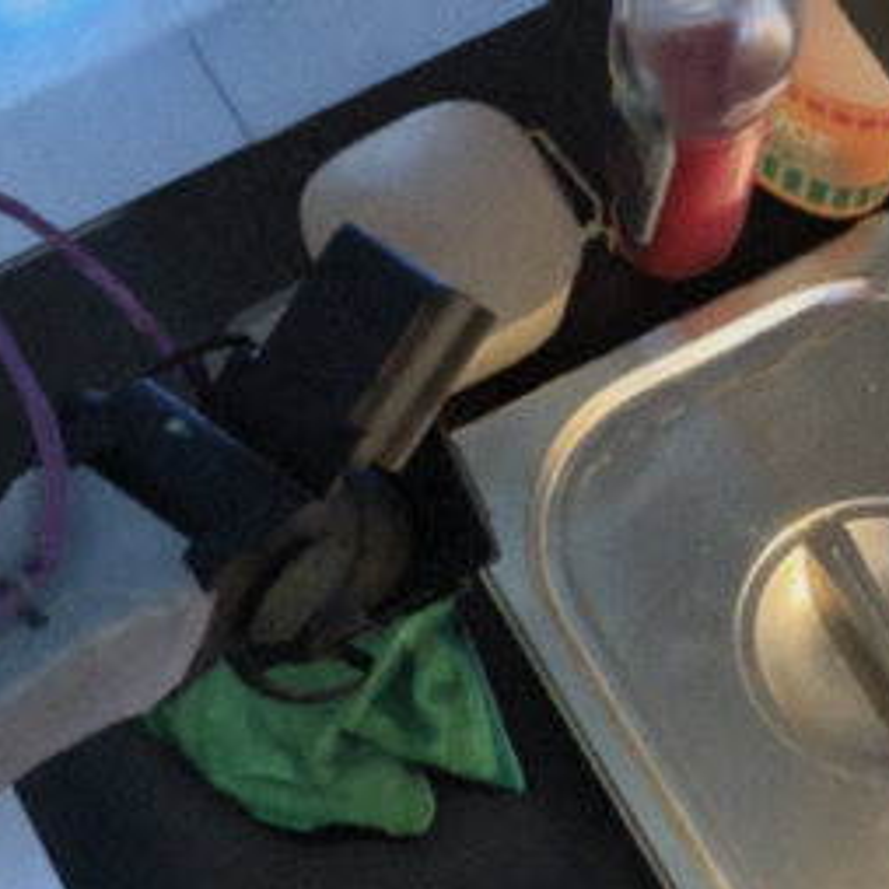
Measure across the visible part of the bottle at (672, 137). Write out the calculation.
Physical size ≈ 6.3 cm
Edge pixels: (606, 135), (766, 140)
Size in the image = √((766 - 606)² + (140 - 135)²) = 160 px
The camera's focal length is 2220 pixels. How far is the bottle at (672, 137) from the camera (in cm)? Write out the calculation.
Distance = focal length × physical size / size in the image = 2220 × 6.3 / 160 = 87.4 cm
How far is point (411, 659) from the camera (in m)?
0.951
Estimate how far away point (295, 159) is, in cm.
102.5
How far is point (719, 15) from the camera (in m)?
0.796
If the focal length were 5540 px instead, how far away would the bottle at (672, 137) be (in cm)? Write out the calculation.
Distance = focal length × physical size / size in the image = 5540 × 6.3 / 160 = 218.1 cm
